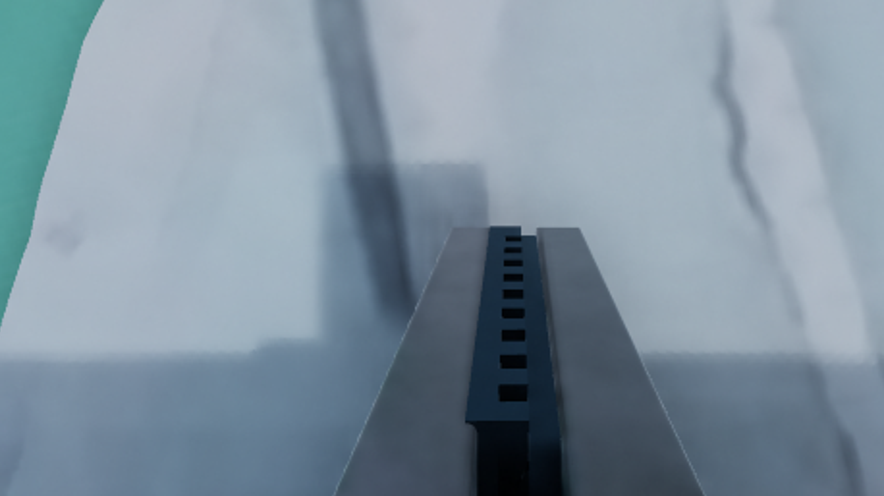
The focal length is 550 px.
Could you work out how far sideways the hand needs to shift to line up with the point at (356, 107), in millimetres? left 30mm
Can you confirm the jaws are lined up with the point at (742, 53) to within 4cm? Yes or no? no
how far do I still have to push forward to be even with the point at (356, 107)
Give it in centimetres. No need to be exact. ~4cm
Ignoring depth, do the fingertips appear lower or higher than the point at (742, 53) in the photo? lower
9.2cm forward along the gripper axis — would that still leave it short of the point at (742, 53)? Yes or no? no
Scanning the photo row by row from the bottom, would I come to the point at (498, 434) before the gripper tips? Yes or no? yes
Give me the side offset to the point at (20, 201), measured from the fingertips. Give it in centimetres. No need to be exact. left 9cm
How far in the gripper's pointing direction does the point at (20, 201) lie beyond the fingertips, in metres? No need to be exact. ~0.04m
